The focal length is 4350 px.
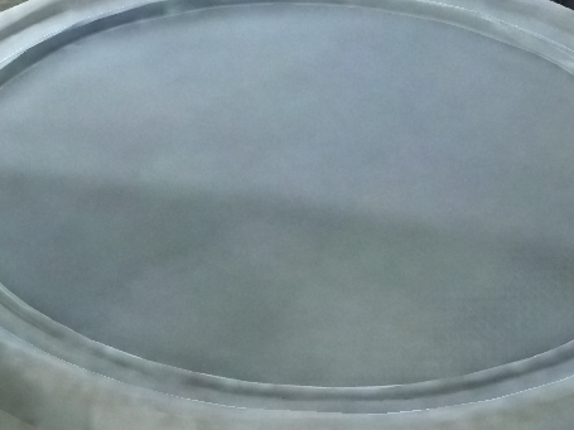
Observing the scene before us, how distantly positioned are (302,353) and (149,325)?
0.68 inches

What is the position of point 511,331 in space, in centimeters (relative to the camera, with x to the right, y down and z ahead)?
(2.5, 1.3, 48.0)

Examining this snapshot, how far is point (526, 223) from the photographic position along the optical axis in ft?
1.634

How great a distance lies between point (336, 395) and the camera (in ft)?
1.528

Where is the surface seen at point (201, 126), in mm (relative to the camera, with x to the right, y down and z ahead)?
(-10, -10, 513)

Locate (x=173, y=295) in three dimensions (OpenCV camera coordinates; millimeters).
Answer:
(-13, 9, 483)

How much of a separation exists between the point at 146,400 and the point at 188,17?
0.085 meters

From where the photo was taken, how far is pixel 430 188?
1.652 ft

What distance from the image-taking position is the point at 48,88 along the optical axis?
51.9cm

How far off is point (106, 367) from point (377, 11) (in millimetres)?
86

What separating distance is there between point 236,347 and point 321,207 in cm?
3.1

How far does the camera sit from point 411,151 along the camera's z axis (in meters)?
0.510

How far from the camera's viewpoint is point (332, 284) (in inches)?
19.13

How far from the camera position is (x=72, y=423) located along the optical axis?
1.534 ft

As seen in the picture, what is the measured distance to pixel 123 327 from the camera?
47.7 cm

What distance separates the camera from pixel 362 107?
51.8 cm
